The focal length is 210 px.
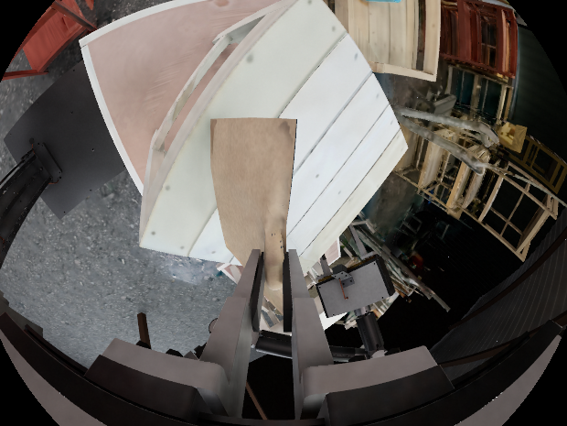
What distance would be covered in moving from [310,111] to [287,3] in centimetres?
11.8

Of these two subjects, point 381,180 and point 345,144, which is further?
point 381,180

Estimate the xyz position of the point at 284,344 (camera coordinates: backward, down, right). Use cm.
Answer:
(-38.6, 27.2, 0.4)

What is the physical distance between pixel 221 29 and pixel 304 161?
0.437m

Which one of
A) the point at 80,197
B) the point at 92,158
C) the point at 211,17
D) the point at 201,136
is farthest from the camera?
the point at 80,197

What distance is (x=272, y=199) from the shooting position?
3.92 inches

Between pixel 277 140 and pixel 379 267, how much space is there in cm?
36.0

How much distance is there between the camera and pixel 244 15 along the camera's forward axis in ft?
1.174

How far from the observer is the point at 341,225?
0.364 metres

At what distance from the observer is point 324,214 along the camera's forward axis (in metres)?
0.317

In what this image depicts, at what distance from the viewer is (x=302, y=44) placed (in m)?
0.149

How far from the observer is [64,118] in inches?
17.23

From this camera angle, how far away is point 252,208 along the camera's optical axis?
118mm

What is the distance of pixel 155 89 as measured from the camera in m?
0.380

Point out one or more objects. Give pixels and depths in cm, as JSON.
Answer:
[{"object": "tan sheet", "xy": [259, 208], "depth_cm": 10.8}]

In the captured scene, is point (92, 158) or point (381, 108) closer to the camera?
point (381, 108)

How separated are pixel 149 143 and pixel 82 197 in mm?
595

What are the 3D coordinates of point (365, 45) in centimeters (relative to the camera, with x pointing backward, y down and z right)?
(-46.6, -50.1, 24.8)
